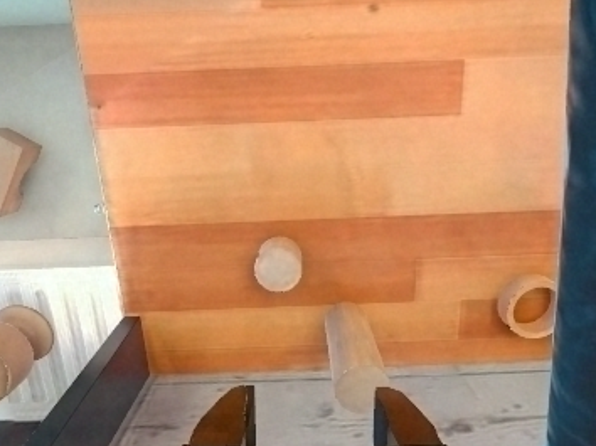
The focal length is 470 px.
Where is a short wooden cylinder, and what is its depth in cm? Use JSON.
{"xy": [282, 275], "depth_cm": 28.6}
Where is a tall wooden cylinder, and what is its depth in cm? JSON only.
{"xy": [354, 382], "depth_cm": 24.2}
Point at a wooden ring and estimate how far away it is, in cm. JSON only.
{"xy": [548, 320], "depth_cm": 32.0}
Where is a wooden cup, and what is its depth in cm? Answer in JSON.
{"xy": [32, 335], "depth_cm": 31.7}
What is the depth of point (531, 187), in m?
0.299
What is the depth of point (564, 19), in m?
0.269
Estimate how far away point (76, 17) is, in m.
0.267
